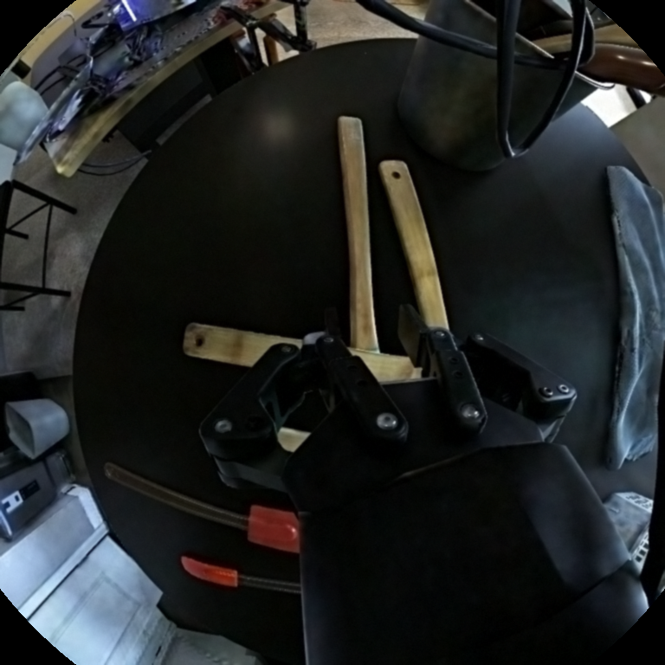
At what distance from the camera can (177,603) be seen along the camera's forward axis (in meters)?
0.242

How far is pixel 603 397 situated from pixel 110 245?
23.23 inches

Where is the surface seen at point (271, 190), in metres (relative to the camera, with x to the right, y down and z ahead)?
(-0.052, -0.121, 0.224)

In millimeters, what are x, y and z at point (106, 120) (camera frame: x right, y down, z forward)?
(-312, -291, 233)

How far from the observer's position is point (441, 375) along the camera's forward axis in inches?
3.69

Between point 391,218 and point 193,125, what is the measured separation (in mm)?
223

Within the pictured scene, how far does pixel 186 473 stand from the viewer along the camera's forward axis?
0.764 ft

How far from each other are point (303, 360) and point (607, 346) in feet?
1.224

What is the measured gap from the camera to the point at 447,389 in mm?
86

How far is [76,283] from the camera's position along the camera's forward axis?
0.939 m

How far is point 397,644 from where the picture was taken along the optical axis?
0.80 inches

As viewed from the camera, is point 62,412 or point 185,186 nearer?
point 185,186

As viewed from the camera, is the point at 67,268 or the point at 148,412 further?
the point at 67,268

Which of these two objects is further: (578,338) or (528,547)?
(578,338)

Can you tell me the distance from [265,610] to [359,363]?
39.3 centimetres

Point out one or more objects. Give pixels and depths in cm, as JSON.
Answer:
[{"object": "wooden spatula", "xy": [419, 253], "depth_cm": 21.5}, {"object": "large red scraper", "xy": [278, 526], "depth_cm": 22.6}, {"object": "small red silicone scraper", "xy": [196, 569], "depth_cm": 23.1}]

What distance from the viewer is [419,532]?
33mm

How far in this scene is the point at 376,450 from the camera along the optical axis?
0.241ft
